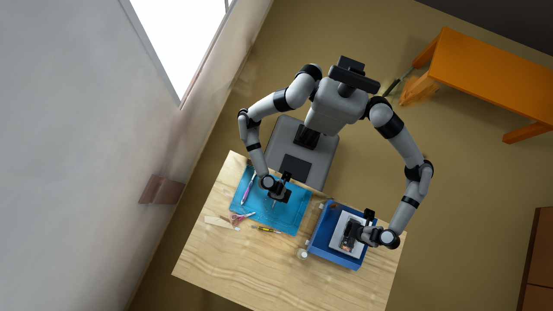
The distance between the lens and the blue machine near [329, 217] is 5.1 feet.
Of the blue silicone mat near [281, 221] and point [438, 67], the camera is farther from point [438, 67].
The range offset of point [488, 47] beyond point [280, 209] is 2.3 feet.
